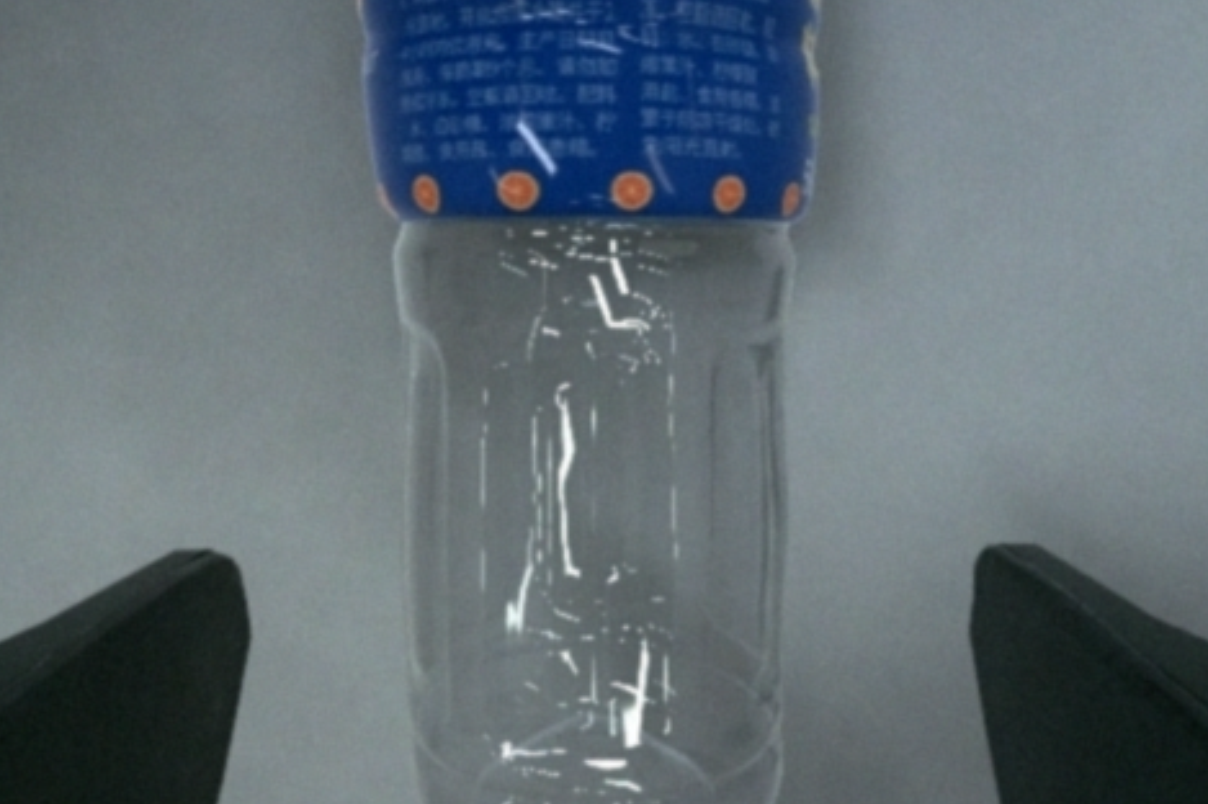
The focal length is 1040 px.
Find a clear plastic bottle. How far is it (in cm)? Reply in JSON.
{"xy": [634, 614], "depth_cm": 14.5}
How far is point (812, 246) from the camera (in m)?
0.189
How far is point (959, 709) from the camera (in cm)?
21.8
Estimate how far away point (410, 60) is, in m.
0.126
